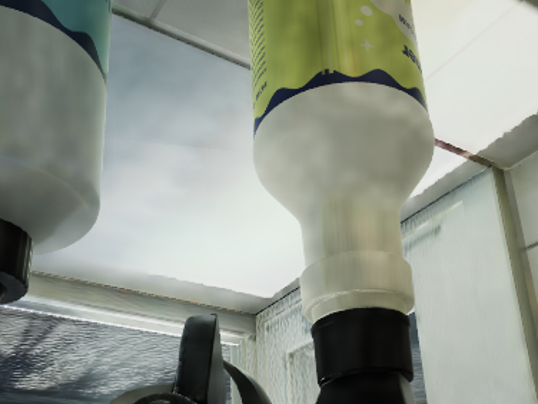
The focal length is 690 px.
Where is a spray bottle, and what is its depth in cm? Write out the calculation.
Position in the image: (346, 17)
Opposite edges: (253, 142), (434, 135)
Size in pixels = sqrt((434 - 253)^2 + (142 - 135)^2) = 181 px
True size ≈ 6.5 cm
Distance from the camera = focal length * true size / size in pixels = 690 * 6.5 / 181 = 24.8 cm
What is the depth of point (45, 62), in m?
0.172
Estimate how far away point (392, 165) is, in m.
0.238
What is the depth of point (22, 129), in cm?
16.1
